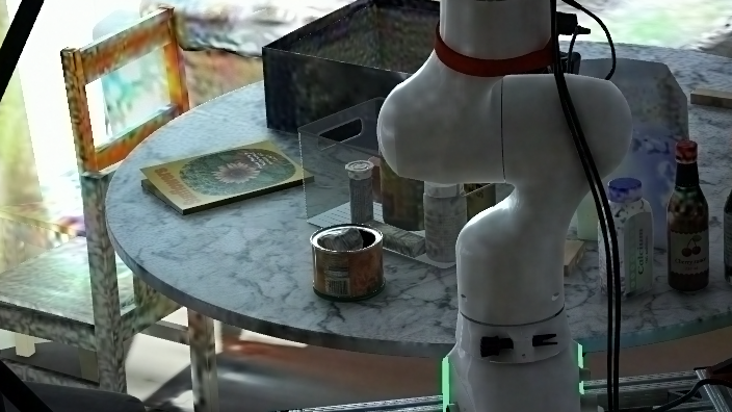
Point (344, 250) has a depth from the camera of 3.38 meters.
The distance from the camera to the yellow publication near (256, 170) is 3.71 meters.
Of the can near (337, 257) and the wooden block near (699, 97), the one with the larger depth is the wooden block.
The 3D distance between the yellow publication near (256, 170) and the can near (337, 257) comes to 0.43 meters.
